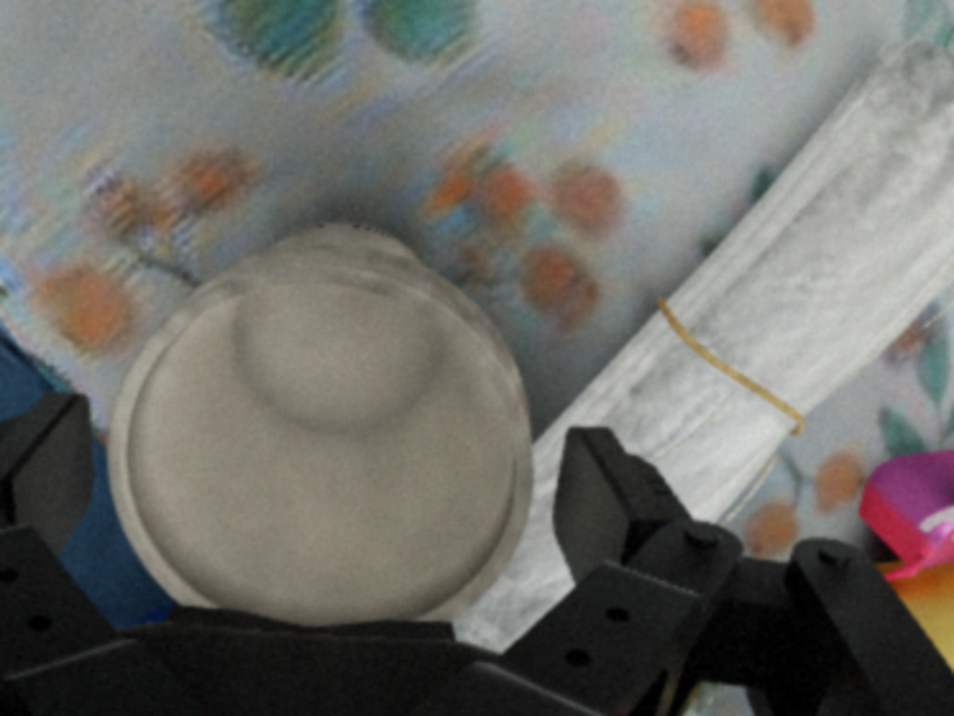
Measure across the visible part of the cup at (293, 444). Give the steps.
Real span ~ 7.2 cm
Opposite edges: (107, 444), (531, 444)
Span in pixels = 531 - 107 = 424 px
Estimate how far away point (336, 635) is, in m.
0.083
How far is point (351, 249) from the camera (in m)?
0.142
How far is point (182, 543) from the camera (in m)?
0.152
